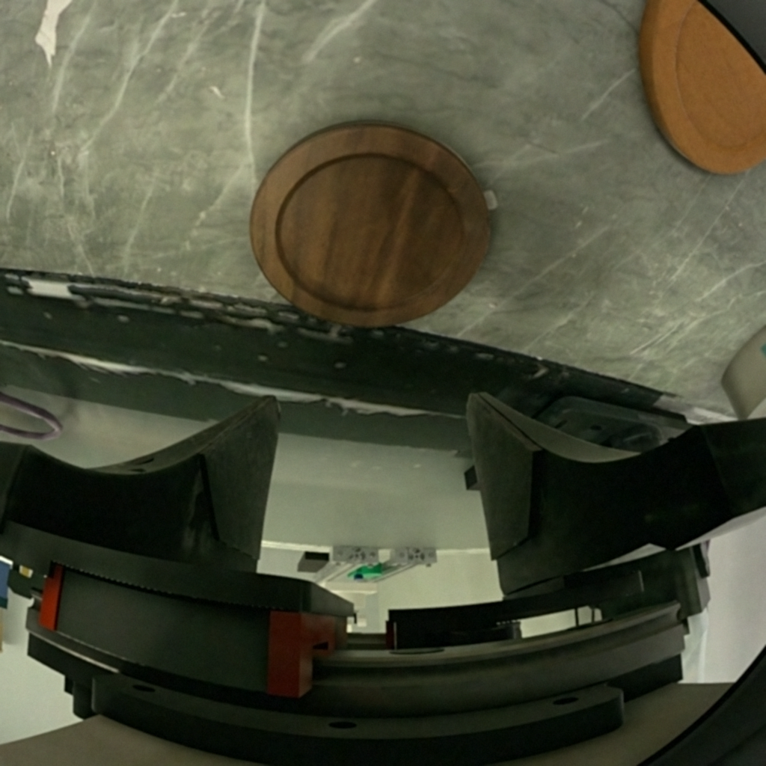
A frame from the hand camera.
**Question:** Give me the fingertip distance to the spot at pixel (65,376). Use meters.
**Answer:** 0.216 metres

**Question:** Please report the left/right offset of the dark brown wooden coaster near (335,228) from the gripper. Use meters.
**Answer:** Left: 0.013 metres

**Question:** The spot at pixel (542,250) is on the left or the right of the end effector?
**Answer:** Right

